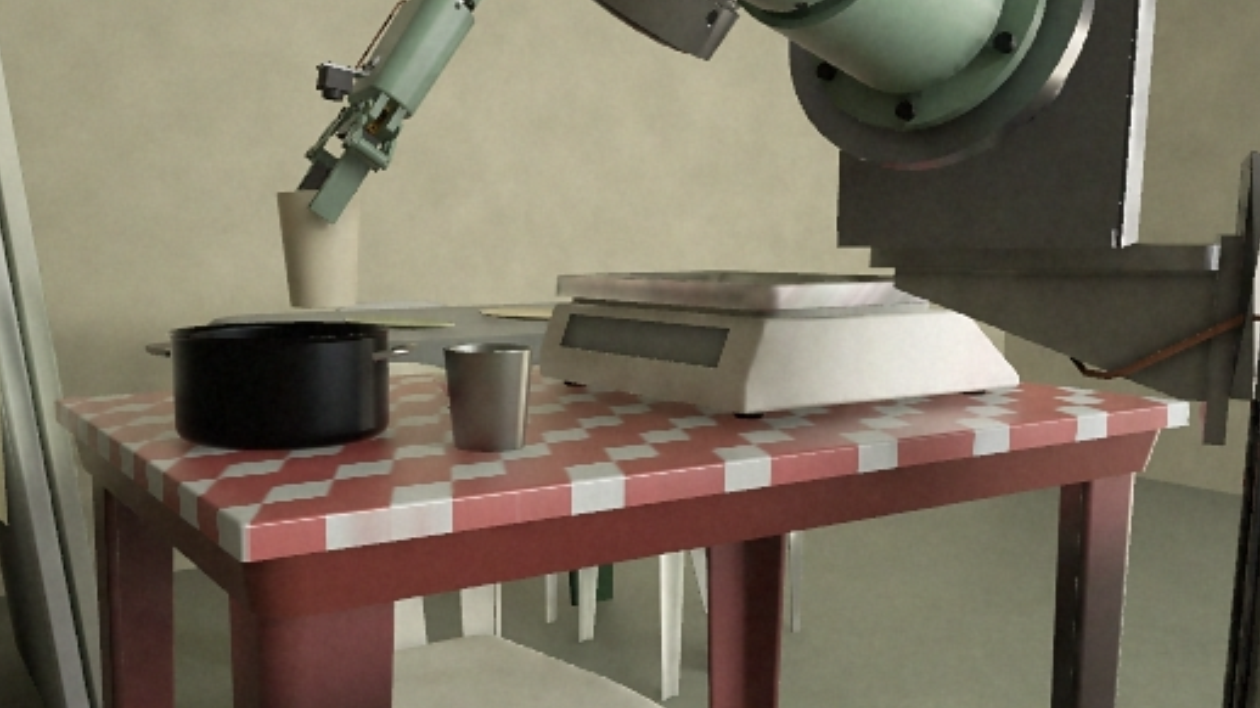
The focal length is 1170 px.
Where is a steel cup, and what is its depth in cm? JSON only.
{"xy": [499, 407], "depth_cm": 85.9}
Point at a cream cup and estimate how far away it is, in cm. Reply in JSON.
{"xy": [334, 263], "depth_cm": 91.7}
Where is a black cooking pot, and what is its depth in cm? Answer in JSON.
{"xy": [317, 385], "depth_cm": 86.8}
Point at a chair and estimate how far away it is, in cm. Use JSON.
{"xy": [670, 570], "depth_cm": 232.2}
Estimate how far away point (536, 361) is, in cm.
190.8
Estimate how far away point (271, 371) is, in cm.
85.7
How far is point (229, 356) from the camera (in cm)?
85.8
